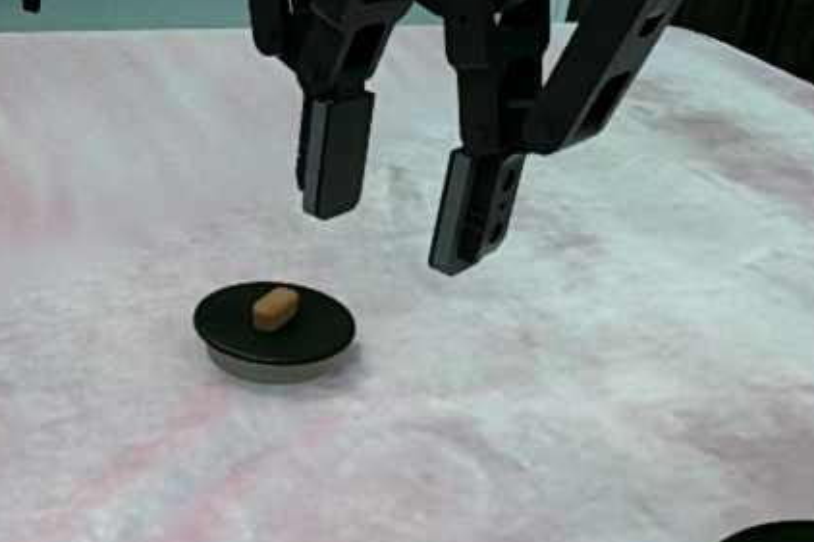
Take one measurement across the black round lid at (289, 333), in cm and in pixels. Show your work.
Real size ≈ 5.6 cm
Edge pixels: (197, 333), (354, 333)
Size in pixels = 354 − 197 = 157 px
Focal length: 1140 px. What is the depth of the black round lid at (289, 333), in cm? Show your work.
Distance from the camera = focal length × real size / size in pixels = 1140 × 5.6 / 157 = 40.7 cm
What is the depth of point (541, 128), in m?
0.290
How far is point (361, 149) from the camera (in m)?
0.356
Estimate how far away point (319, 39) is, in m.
0.327
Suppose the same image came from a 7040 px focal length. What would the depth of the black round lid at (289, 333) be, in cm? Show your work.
Distance from the camera = focal length × real size / size in pixels = 7040 × 5.6 / 157 = 251.1 cm
